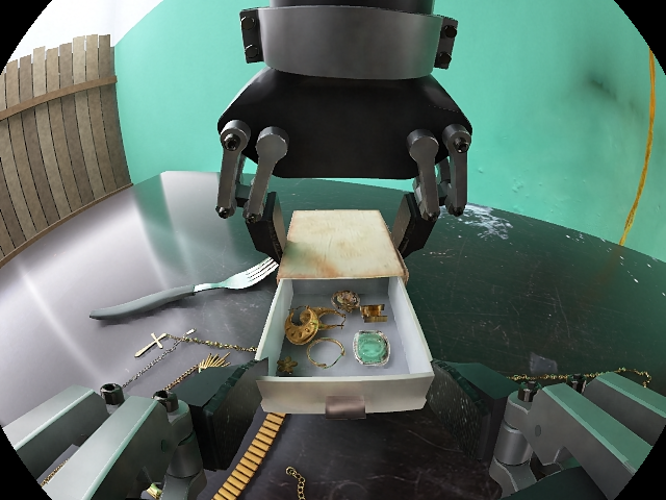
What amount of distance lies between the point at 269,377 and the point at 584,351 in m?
0.23

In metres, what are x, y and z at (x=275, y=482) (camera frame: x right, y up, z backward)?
(-0.026, -0.107, -0.083)

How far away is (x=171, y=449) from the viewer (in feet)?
0.10

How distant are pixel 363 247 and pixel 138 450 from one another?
0.484ft

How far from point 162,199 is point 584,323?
0.61 m

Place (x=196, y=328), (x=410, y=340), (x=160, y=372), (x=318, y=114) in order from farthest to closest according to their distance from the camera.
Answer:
(x=196, y=328) → (x=160, y=372) → (x=410, y=340) → (x=318, y=114)

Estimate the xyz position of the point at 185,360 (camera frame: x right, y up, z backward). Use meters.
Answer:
(-0.095, -0.072, -0.138)

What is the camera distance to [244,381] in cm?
6.6

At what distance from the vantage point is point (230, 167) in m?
0.09

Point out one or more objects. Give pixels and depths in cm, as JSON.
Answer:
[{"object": "gold crescent earring", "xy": [290, 331], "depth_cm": 12.3}, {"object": "grey handled fork", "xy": [234, 282], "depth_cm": 20.2}, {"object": "cream box sleeve", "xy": [330, 257], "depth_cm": 14.9}]

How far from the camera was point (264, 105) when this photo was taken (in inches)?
2.87

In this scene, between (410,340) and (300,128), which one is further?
(410,340)

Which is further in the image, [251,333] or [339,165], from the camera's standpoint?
[251,333]

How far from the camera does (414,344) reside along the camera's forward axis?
10.1 cm

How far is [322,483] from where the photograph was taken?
3.30 inches

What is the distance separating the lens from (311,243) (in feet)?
0.53

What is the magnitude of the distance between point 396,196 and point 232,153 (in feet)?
1.09

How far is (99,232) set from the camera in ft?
0.97
